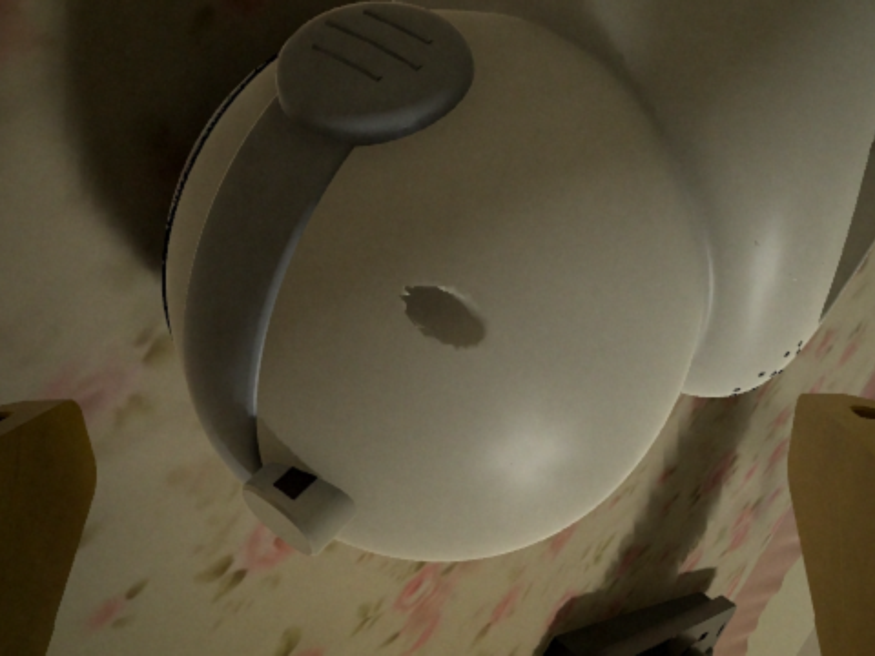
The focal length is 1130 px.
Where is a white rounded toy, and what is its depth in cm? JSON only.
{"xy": [620, 201], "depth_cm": 16.0}
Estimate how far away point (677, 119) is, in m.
0.174
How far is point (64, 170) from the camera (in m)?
0.176
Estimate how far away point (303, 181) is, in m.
0.149
